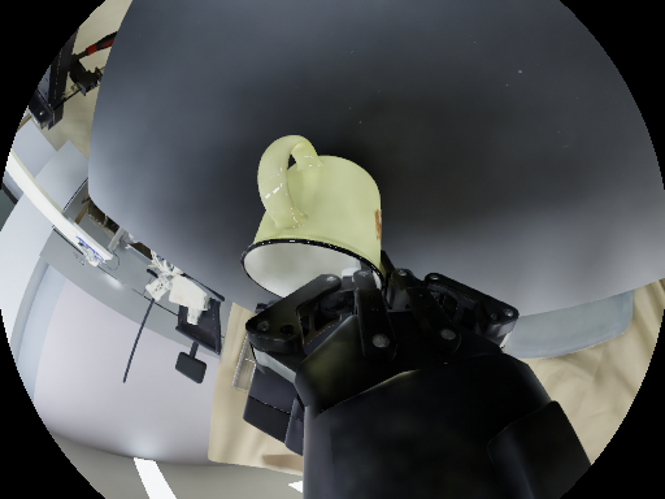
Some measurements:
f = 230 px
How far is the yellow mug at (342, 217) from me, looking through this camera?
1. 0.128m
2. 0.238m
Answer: 1. 0.128m
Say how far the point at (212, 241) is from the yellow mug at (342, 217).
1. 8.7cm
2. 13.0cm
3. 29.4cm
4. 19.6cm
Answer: 3. 29.4cm
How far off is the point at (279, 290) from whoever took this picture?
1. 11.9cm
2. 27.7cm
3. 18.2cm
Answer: 3. 18.2cm
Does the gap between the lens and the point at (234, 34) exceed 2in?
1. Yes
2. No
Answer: 1. Yes
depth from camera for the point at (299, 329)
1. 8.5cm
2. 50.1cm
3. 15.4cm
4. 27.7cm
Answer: 1. 8.5cm
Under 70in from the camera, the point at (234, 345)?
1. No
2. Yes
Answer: 2. Yes
